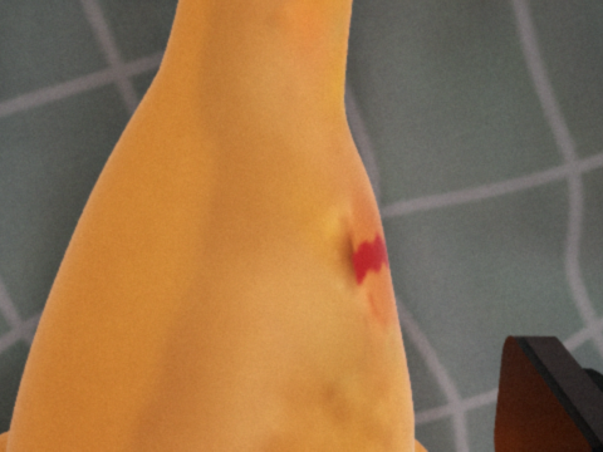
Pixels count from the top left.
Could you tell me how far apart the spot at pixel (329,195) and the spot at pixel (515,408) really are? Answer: ~4.3 cm.
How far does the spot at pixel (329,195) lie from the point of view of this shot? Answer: ~15.3 cm.
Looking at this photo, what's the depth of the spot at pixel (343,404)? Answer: ~15.3 cm.
